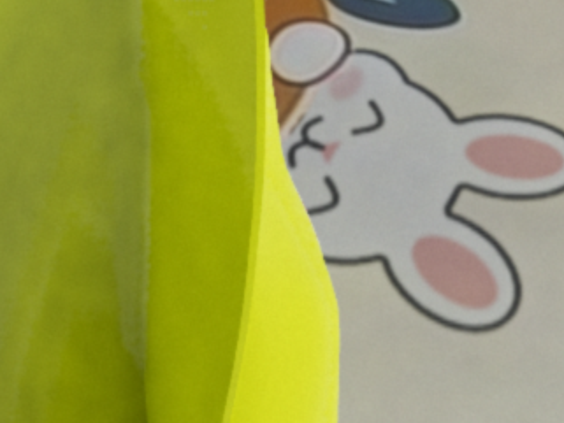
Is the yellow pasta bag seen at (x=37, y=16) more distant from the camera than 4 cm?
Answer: yes
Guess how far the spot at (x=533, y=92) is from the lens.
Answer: 44.1 cm
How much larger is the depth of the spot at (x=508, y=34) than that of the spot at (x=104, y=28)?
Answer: 38.5 cm
